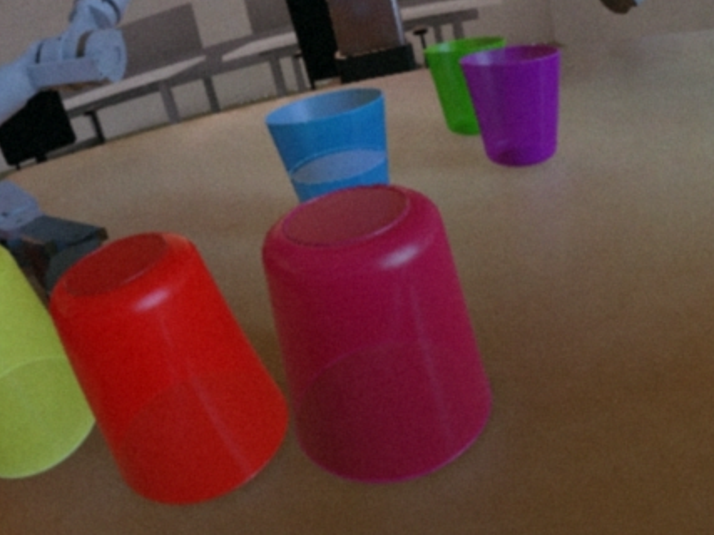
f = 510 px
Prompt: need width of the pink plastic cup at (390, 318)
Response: 6.1 cm

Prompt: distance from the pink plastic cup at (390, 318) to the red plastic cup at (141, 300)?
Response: 7.3 cm

